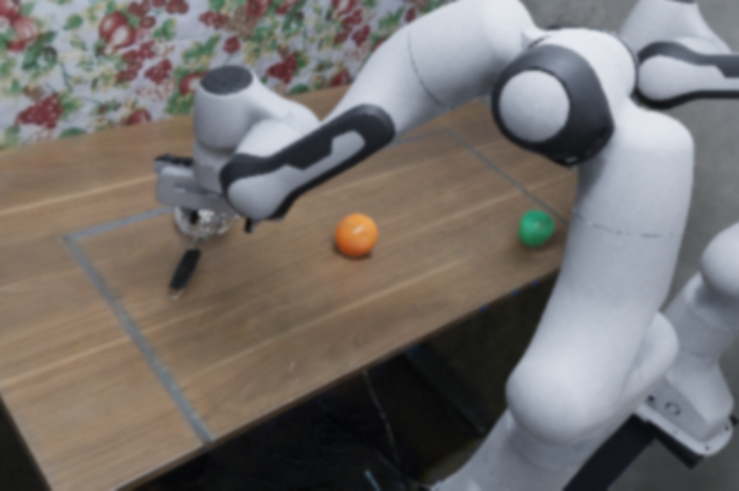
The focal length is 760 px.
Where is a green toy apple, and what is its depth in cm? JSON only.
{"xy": [534, 232], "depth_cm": 160.1}
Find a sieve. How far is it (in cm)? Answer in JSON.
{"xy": [190, 264], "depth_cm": 131.0}
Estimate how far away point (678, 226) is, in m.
0.756
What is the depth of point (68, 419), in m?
1.053
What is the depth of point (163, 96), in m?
1.623
